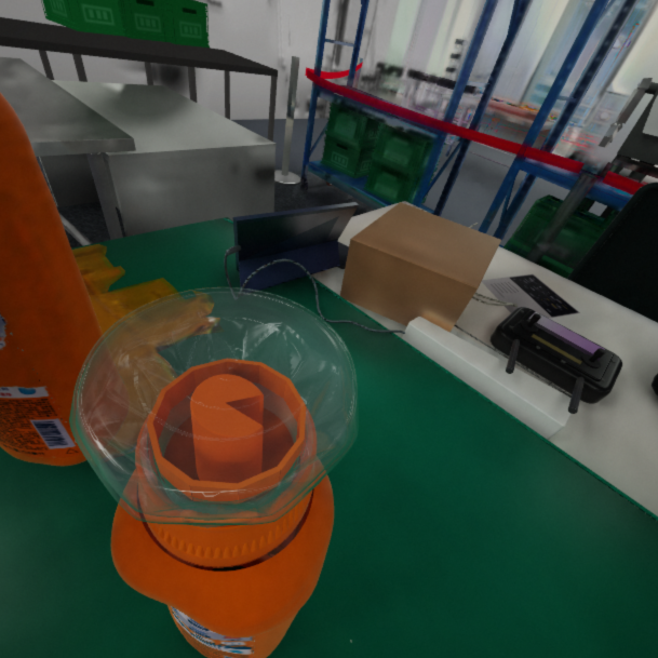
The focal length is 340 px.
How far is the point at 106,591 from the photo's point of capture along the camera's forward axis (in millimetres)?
259

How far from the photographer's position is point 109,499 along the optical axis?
30.9 cm

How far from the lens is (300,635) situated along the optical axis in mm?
263

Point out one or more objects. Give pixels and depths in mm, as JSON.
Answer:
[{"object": "black electronic controller", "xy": [581, 356], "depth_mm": 591}, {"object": "cardboard box", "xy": [415, 279], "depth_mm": 557}]

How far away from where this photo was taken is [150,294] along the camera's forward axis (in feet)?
1.767

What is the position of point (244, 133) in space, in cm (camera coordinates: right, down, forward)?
(-44.6, -99.8, 181.3)

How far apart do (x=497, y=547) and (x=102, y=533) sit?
1.279ft

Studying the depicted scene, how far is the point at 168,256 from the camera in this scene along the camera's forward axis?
62.6cm

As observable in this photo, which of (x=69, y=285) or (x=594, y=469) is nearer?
(x=69, y=285)

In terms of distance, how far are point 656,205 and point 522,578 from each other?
1167 mm

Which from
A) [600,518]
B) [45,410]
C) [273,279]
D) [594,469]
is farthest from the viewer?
[273,279]

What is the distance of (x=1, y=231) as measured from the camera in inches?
5.75

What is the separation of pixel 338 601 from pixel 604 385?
53.3 centimetres

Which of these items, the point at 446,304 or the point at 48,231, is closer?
the point at 48,231

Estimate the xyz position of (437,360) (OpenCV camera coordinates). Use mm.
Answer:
(178, 57, 568)

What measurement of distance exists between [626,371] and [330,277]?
1.984 ft

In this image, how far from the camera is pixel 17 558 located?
0.264 meters

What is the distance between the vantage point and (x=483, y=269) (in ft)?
1.865
